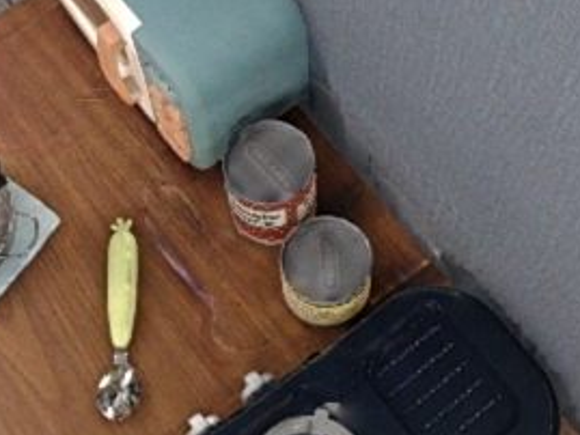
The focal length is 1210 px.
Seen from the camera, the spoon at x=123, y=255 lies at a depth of 35.7 in.
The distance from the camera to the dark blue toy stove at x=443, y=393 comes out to 33.0 in.
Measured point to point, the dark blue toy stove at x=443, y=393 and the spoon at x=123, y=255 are 10.1 in apart.
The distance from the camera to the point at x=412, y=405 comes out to 32.8 in.
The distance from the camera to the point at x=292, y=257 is 34.2 in.
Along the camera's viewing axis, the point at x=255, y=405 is 32.9 in out.
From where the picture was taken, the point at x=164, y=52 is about 32.1 in away.
